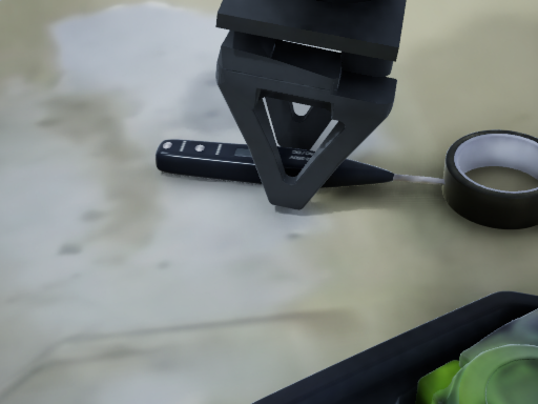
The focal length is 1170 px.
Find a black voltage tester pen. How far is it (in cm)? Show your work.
Location: (174, 162)
Opposite edges: (207, 178), (211, 142)
Size in the image = √((211 − 207)² + (178 − 142)²) = 36 px
Physical size ≈ 1.7 cm
Distance from the camera = focal length × physical size ÷ size in the image = 1170 × 1.7 ÷ 36 = 55.2 cm
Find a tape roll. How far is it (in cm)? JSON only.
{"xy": [505, 145], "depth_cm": 51.9}
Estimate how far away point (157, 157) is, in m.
0.51
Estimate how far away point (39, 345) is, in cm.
43.5
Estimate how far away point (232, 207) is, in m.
0.50
